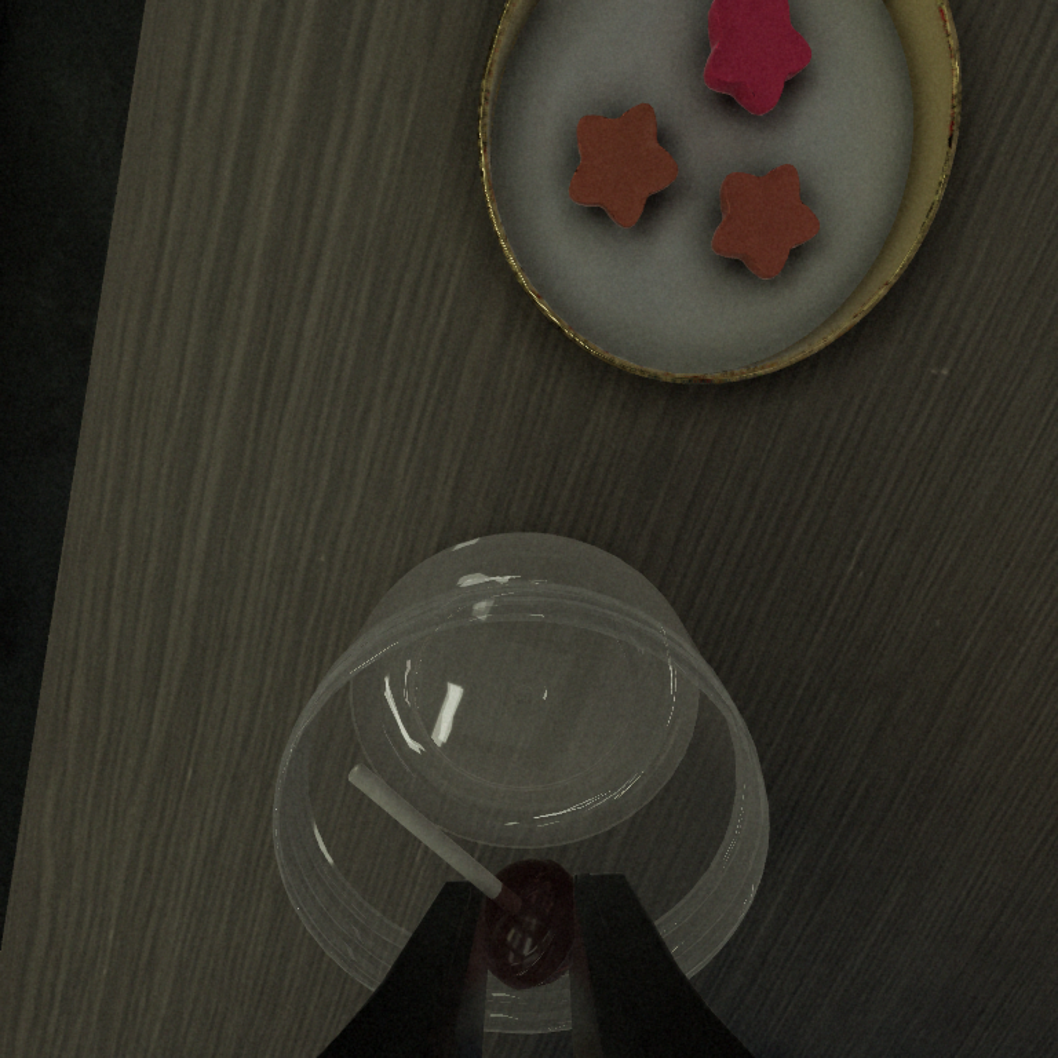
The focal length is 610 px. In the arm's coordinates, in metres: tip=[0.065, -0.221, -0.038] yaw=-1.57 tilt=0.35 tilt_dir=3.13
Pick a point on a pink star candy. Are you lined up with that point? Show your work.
Pink star candy: pixel (768, 37)
Spot straight below the gripper: (531, 738)
Gap right in the picture ≈ 0.041 m
Gap up in the picture ≈ 0.144 m
Picture right, in the arm's axes = (cos(yaw), sin(yaw)) = (cos(-1.57), sin(-1.57)) = (0.001, -1.000)
Picture up, in the arm's axes = (-sin(yaw), cos(yaw)) = (1.000, 0.001)
Move = gap right · picture right + gap up · picture up = 0.041 · (0.001, -1.000) + 0.144 · (1.000, 0.001) = (0.144, -0.041) m
Target = tip + move = (0.065, -0.221) + (0.144, -0.041) = (0.209, -0.262) m
Distance to move = √(0.144² + (-0.041)²) = 0.150 m
Lined up (within 0.02 m)? 0.150 ≥ 0.02, so no
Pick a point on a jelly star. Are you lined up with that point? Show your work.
Jelly star: pixel (644, 166)
Spot straight below the gripper: (531, 738)
Gap right in the picture ≈ 0.020 m
Gap up in the picture ≈ 0.123 m
Picture right, in the arm's axes = (cos(yaw), sin(yaw)) = (cos(-1.57), sin(-1.57)) = (0.001, -1.000)
Picture up, in the arm's axes = (-sin(yaw), cos(yaw)) = (1.000, 0.001)
Move = gap right · picture right + gap up · picture up = 0.020 · (0.001, -1.000) + 0.123 · (1.000, 0.001) = (0.123, -0.020) m
Target = tip + move = (0.065, -0.221) + (0.123, -0.020) = (0.188, -0.241) m
Distance to move = √(0.123² + (-0.020)²) = 0.125 m
Lined up (within 0.02 m)? 0.125 ≥ 0.02, so no
